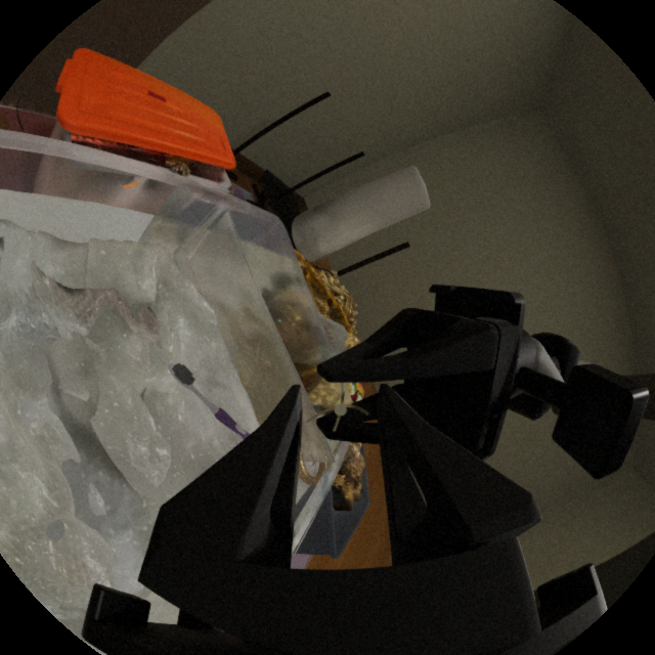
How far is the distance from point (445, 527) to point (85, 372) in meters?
0.247

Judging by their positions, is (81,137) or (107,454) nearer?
(107,454)

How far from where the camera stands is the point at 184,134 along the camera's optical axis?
0.462 metres

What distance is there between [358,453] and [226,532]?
91.0 centimetres

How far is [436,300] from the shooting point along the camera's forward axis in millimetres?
174

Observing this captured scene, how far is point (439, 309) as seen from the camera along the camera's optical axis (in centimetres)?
17.2

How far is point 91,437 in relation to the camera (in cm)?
14.4

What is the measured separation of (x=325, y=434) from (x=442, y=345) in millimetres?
63

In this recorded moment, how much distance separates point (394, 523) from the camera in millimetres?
77

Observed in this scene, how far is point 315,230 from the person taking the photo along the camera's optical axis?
3.329 ft

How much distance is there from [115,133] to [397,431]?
0.572 meters

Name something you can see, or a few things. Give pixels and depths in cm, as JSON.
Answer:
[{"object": "black stand", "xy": [350, 159], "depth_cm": 136.2}, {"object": "orange box lid", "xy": [189, 123], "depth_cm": 49.2}]

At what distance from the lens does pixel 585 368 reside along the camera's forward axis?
0.085 metres

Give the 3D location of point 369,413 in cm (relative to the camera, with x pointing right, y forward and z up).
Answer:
(2.2, 13.9, -4.6)

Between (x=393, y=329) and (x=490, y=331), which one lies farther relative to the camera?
(x=393, y=329)

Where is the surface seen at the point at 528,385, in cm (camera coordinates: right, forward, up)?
(11.5, 12.5, -3.3)

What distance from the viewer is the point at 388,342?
0.140 meters

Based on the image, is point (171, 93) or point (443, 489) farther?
point (171, 93)
